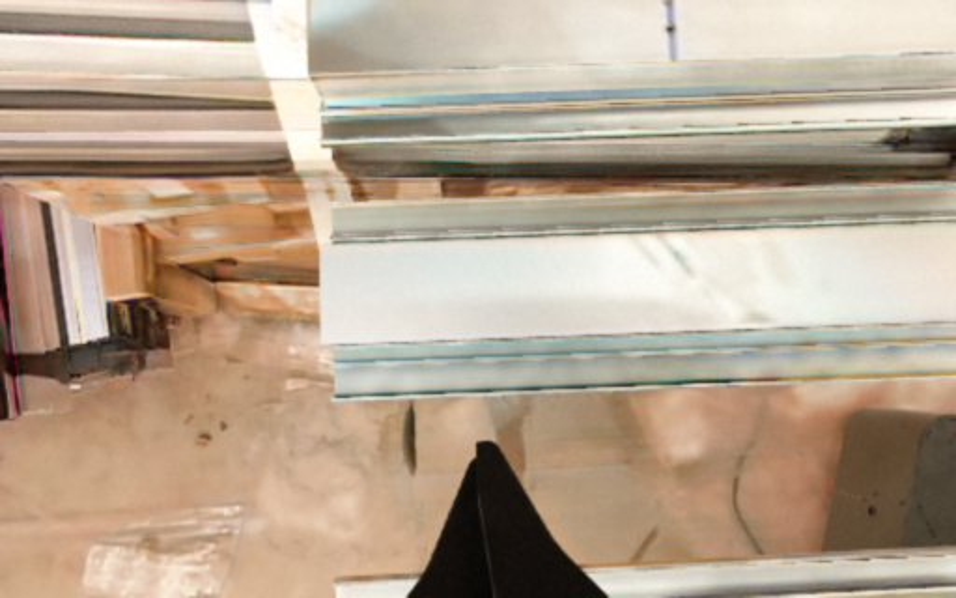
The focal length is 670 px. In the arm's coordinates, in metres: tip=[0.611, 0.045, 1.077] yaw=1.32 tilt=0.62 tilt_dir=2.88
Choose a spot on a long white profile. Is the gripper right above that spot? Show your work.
Long white profile: at (437, 318)
Where the gripper would land: (470, 375)
Error right in the picture ≈ -0.014 m
Error up in the picture ≈ 0.037 m
Picture right, in the arm's axes = (cos(yaw), sin(yaw)) = (cos(1.32), sin(1.32)) = (0.248, 0.969)
Picture up, in the arm's axes = (-sin(yaw), cos(yaw)) = (-0.969, 0.248)
Move = error right × picture right + error up × picture up = -0.014 × (0.248, 0.969) + 0.037 × (-0.969, 0.248) = (-0.039, -0.004) m
Target = tip + move = (0.611, 0.045) + (-0.039, -0.004) = (0.572, 0.041) m
Length of the move = √((-0.039)² + (-0.004)²) = 0.039 m
Lined up (within 0.02 m)? 0.039 ≥ 0.02, so no
